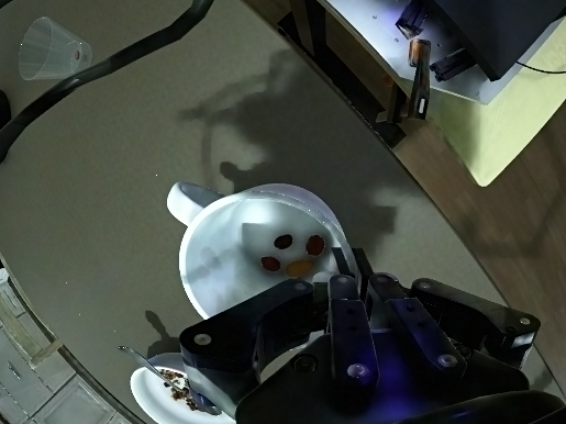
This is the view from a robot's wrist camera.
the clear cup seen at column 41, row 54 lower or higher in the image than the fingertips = higher
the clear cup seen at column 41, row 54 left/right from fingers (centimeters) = 35.4 left
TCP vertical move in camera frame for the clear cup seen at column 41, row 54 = up
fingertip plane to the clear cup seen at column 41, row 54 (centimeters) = 12.0
